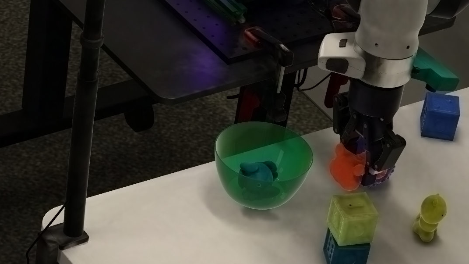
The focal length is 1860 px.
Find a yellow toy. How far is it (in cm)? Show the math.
Position in the image: (422, 223)
Edges: (420, 211), (439, 221)
Size in pixels = √((439 − 420)² + (221 − 211)²) = 21 px
Actual size ≈ 3.3 cm
Distance = focal length × actual size ÷ size in pixels = 1860 × 3.3 ÷ 21 = 292.3 cm
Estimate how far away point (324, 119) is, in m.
4.151
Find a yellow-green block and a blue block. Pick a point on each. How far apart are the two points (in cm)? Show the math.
Yellow-green block: at (359, 218), depth ≈ 268.5 cm
Blue block: at (442, 112), depth ≈ 300.8 cm
Gap across the image ≈ 24.6 cm
Depth gap = 300.8 − 268.5 = 32.3 cm
Total distance = √(gap across the image² + depth gap²) = √(24.6² + 32.3²) = 40.6 cm
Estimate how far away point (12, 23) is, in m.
4.283
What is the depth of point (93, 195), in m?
3.839
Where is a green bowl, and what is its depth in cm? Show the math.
Position in the image: (297, 160)
Edges: (215, 165), (311, 165)
Size in pixels = 311 − 215 = 96 px
Actual size ≈ 14.9 cm
Distance = focal length × actual size ÷ size in pixels = 1860 × 14.9 ÷ 96 = 288.7 cm
